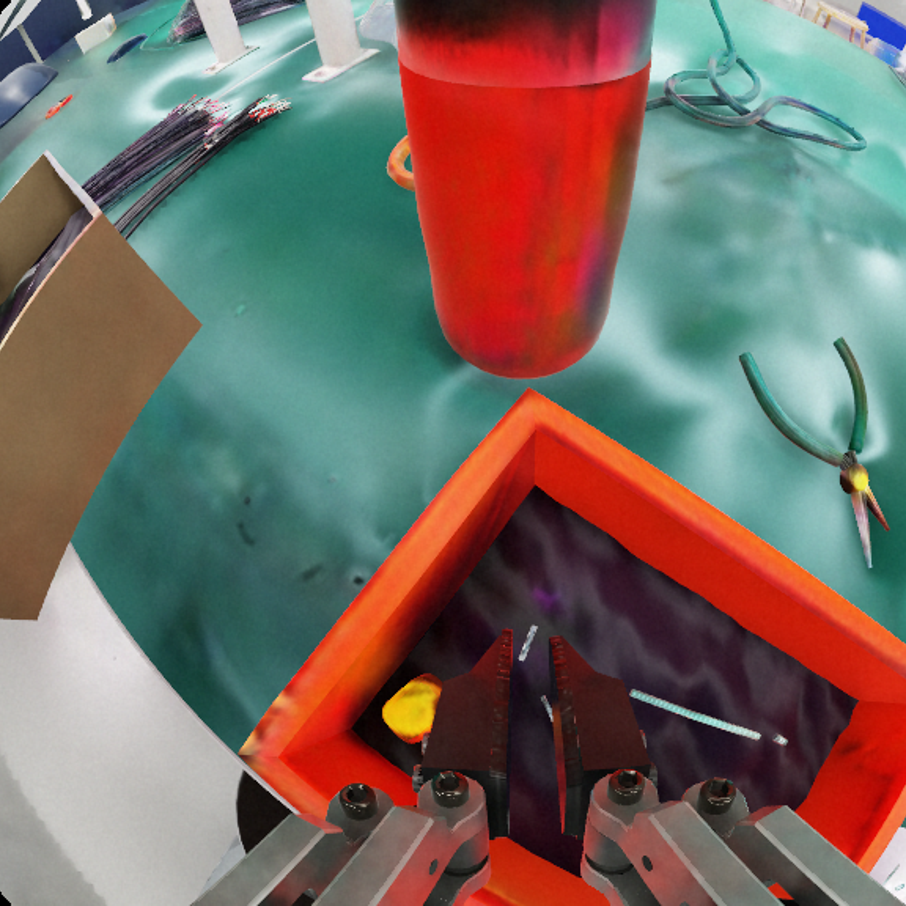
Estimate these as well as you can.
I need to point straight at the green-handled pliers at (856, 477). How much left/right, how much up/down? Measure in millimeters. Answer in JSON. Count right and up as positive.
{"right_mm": 143, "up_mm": 36}
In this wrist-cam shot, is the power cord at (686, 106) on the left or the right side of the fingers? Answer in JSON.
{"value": "right"}
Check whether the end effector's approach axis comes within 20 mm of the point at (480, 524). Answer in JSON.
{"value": false}
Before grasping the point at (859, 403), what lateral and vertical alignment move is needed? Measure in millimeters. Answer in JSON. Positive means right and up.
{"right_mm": 158, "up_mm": 68}
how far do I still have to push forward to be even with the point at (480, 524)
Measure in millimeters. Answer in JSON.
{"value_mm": 12}
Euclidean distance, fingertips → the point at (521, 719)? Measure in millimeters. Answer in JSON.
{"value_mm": 37}
